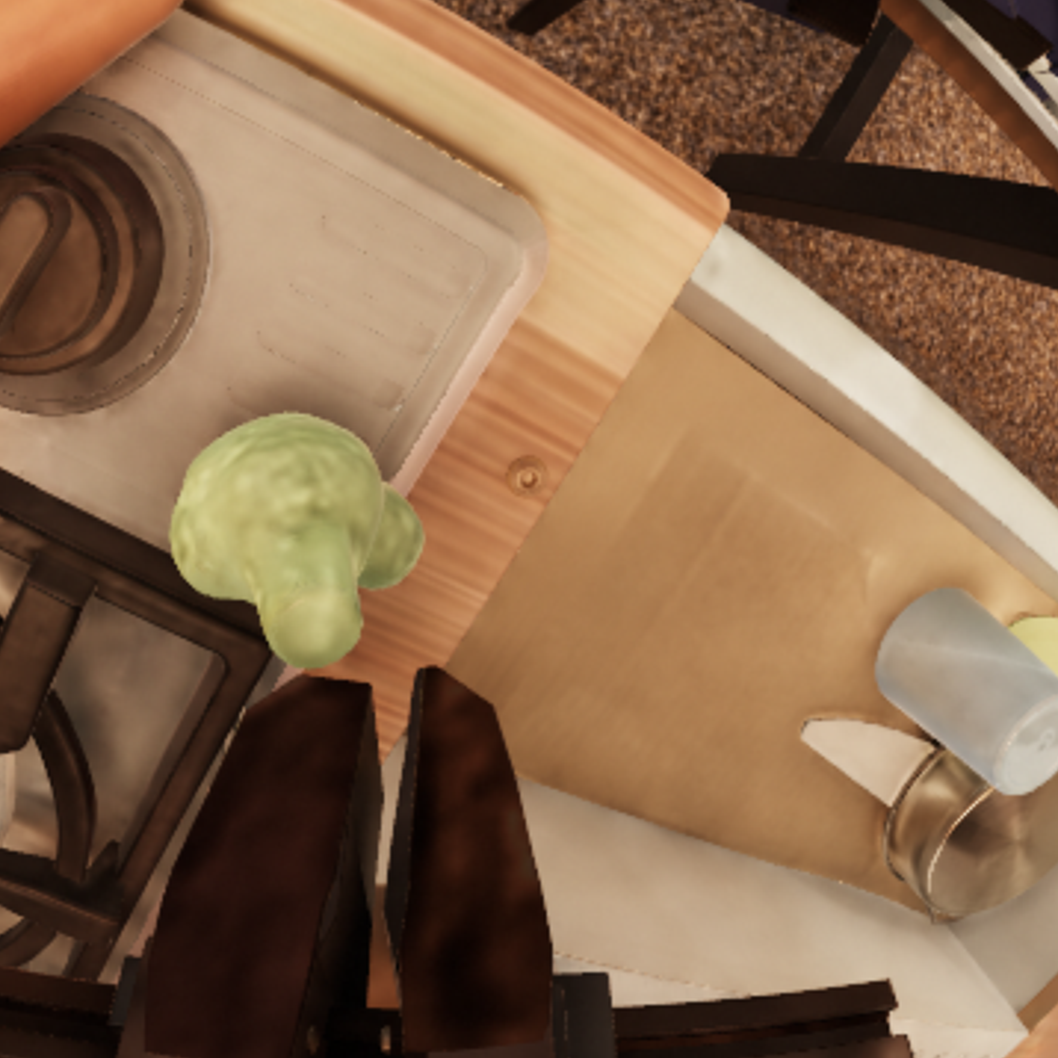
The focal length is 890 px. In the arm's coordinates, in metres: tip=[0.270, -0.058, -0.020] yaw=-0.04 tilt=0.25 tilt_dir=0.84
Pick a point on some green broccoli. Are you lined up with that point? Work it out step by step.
Green broccoli: at (297, 542)
Where the gripper would land: (366, 554)
Gap right in the image ≈ -0.010 m
Gap up in the image ≈ 0.022 m
Image right, in the arm's axes = (cos(yaw), sin(yaw)) = (cos(-0.04), sin(-0.04)) = (0.999, -0.040)
Image up, in the arm's axes = (-sin(yaw), cos(yaw)) = (0.040, 0.999)
Move = gap right * image right + gap up * image up = -0.010 * (0.999, -0.040) + 0.022 * (0.040, 0.999) = (-0.009, 0.022) m
Target = tip + move = (0.270, -0.058) + (-0.009, 0.022) = (0.261, -0.036) m
Distance to move = sqrt((-0.009)^2 + 0.022^2) = 0.024 m
Lined up (within 0.02 m)? 0.024 >= 0.02, so no
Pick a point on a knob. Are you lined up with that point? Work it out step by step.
Knob: at (48, 285)
Where the gripper would land: (366, 554)
Gap right in the image ≈ -0.042 m
Gap up in the image ≈ 0.052 m
Image right, in the arm's axes = (cos(yaw), sin(yaw)) = (cos(-0.04), sin(-0.04)) = (0.999, -0.040)
Image up, in the arm's axes = (-sin(yaw), cos(yaw)) = (0.040, 0.999)
Move = gap right * image right + gap up * image up = -0.042 * (0.999, -0.040) + 0.052 * (0.040, 0.999) = (-0.040, 0.054) m
Target = tip + move = (0.270, -0.058) + (-0.040, 0.054) = (0.230, -0.004) m
Distance to move = sqrt((-0.040)^2 + 0.054^2) = 0.067 m
Lined up (within 0.02 m)? 0.067 >= 0.02, so no
